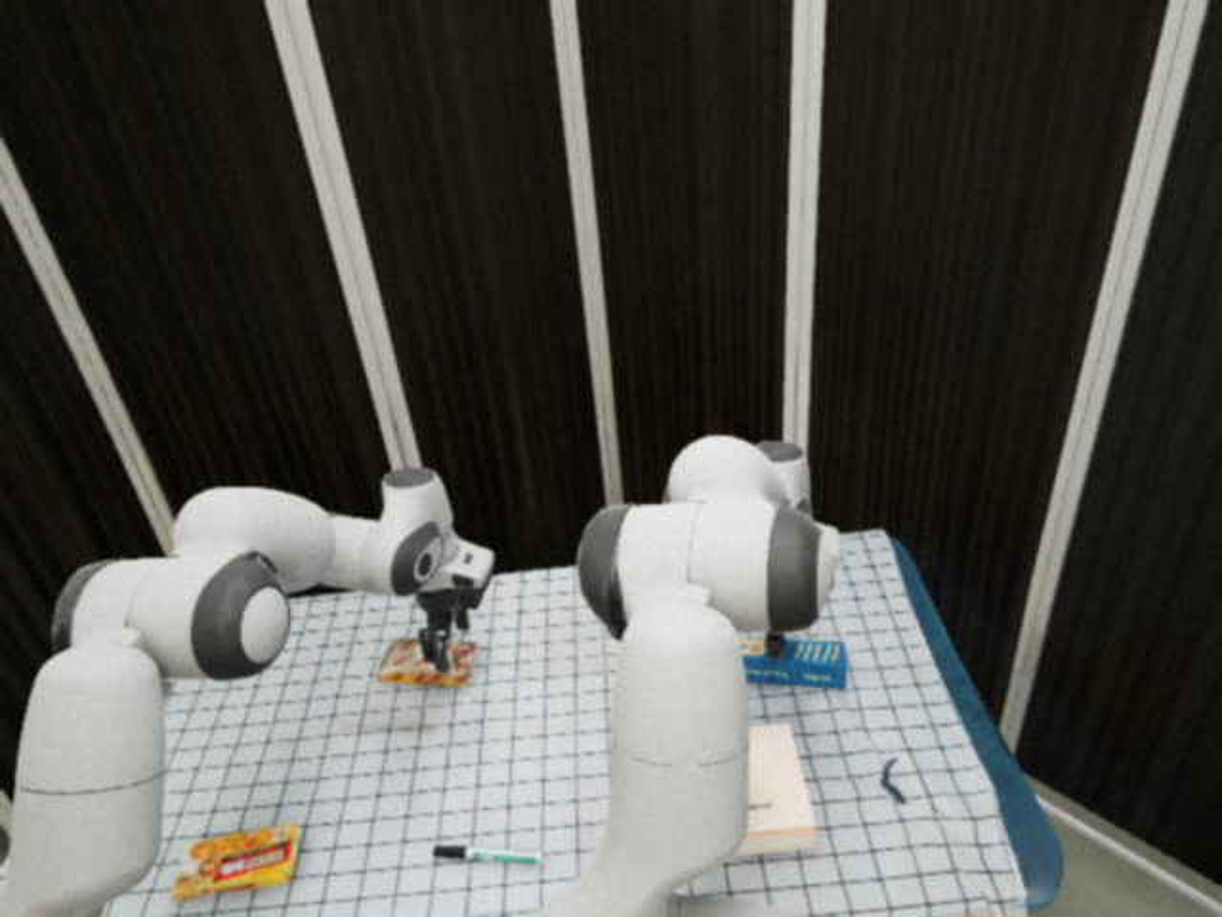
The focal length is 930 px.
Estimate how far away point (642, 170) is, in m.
1.78
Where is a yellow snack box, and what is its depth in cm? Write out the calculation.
Position in the image: (224, 866)
Edge pixels: (177, 873), (297, 851)
Span in the image = sqrt((297 - 177)^2 + (873 - 851)^2) = 122 px
Actual span: about 15.7 cm
Depth = focal length * actual span / span in the image = 930 * 15.7 / 122 = 119.7 cm
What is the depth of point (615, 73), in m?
1.72
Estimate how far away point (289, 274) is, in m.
1.62
